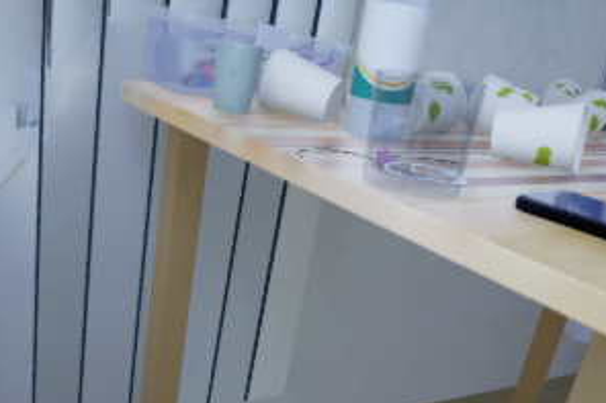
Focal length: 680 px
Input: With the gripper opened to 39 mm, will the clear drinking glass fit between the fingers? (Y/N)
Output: N
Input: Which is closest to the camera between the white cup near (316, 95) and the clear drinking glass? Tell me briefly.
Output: The clear drinking glass is closer to the camera.
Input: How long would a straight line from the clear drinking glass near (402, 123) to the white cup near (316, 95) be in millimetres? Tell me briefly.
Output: 289 mm
